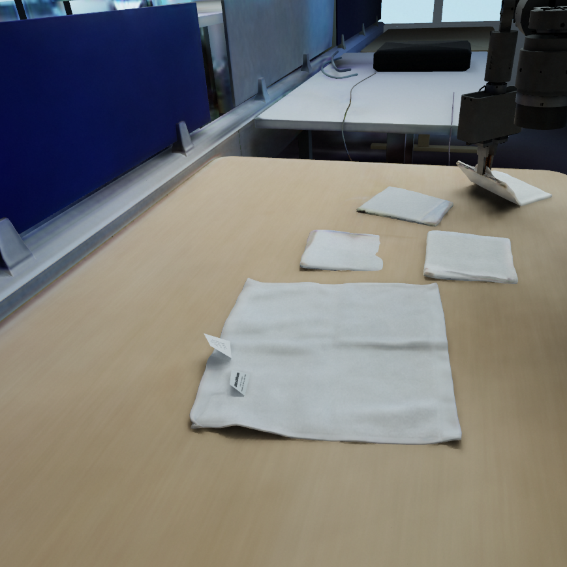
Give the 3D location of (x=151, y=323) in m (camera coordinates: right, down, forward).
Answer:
(-0.194, 0.059, 0.718)

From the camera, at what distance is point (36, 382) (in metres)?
0.630

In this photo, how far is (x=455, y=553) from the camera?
41.1 centimetres

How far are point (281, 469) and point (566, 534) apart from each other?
26.1cm

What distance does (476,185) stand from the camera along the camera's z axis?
107.8cm

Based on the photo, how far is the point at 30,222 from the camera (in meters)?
0.813

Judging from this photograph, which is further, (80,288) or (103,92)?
(103,92)

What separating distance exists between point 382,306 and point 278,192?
0.500 meters

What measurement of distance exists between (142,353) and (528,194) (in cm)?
84.0

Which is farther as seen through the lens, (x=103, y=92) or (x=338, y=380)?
(x=103, y=92)

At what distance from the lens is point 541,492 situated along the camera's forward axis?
0.449 metres

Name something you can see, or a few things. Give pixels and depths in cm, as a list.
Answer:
- white towel (322, 368): 60.8 cm
- folded towel (505, 189): 92.5 cm

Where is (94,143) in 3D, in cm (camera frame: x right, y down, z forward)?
(-36.3, -27.0, 93.2)

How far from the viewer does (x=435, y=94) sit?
5.550 ft

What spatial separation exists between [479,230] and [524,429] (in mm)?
475

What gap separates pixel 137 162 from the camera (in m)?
1.068

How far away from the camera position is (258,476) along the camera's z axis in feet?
1.604

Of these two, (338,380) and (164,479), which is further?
(338,380)
